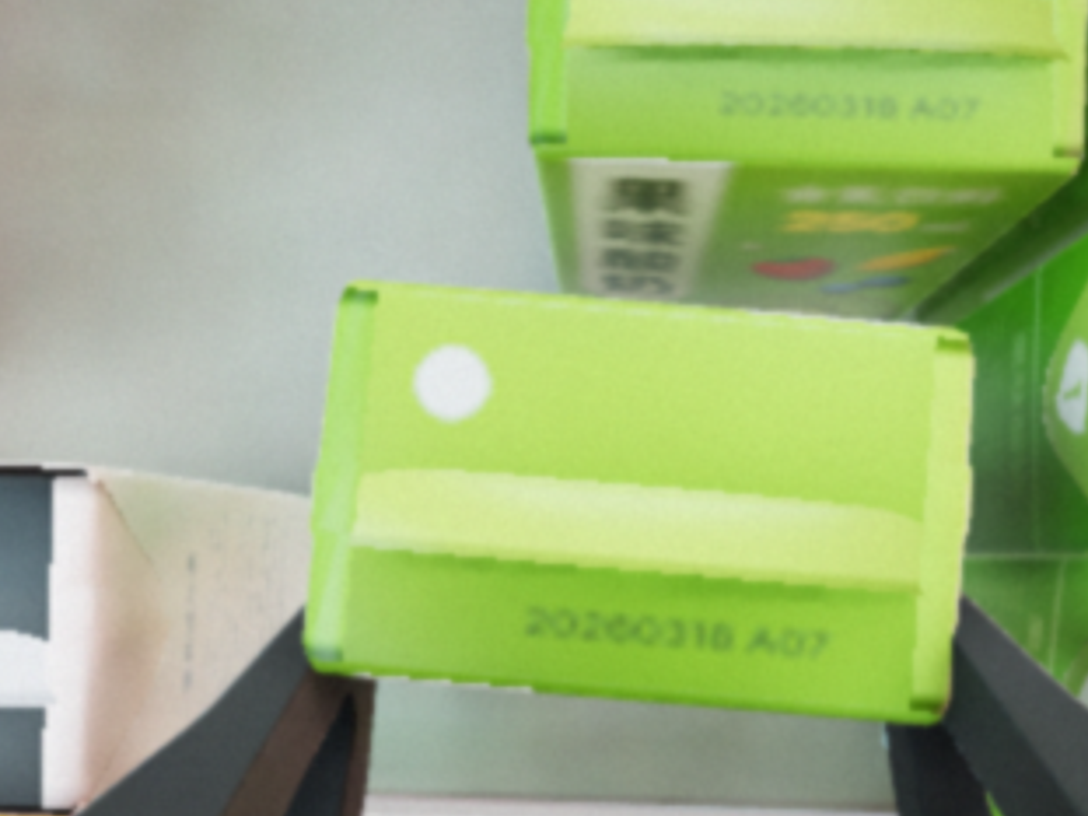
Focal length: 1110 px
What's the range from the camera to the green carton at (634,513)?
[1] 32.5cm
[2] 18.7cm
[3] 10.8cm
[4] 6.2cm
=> [3] 10.8cm
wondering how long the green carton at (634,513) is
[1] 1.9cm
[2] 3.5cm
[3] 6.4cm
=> [3] 6.4cm
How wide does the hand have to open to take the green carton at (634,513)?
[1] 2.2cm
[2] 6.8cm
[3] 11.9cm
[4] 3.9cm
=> [4] 3.9cm
